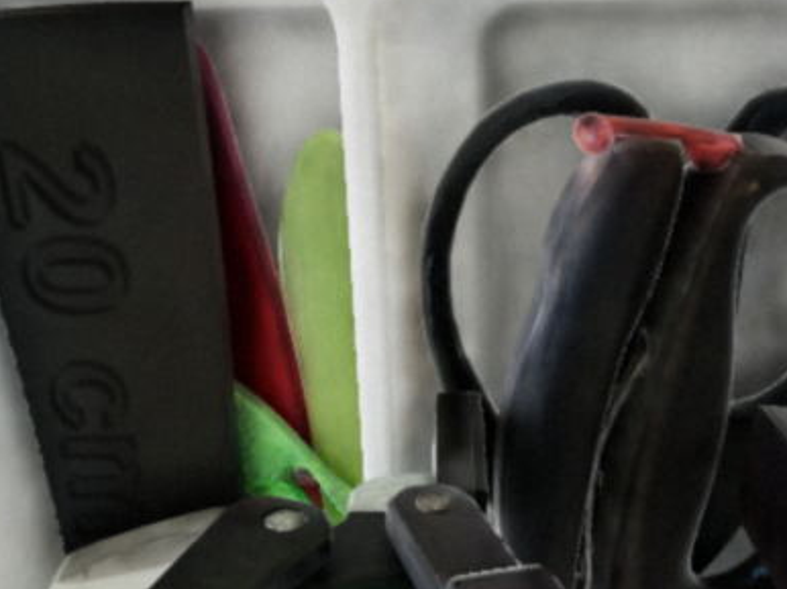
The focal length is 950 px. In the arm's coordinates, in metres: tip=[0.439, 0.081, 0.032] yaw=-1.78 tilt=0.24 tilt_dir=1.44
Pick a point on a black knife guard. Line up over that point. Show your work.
Black knife guard: at (107, 384)
Spot straight below the gripper: (612, 427)
Gap right in the image ≈ -0.105 m
Gap up in the image ≈ -0.008 m (measured parallel to the ground, though from here the point appears above the landing spot)
Image right, in the arm's axes = (cos(yaw), sin(yaw)) = (cos(-1.78), sin(-1.78)) = (-0.208, -0.978)
Image up, in the arm's axes = (-sin(yaw), cos(yaw)) = (0.978, -0.208)
Move = gap right × image right + gap up × image up = -0.105 × (-0.208, -0.978) + (-0.008) × (0.978, -0.208) = (0.014, 0.104) m
Goal = tip + move = (0.439, 0.081) + (0.014, 0.104) = (0.453, 0.185) m
Distance to move = √(0.014² + 0.104²) = 0.105 m
Lined up to begin with (within 0.02 m)? 0.105 ≥ 0.02, so no
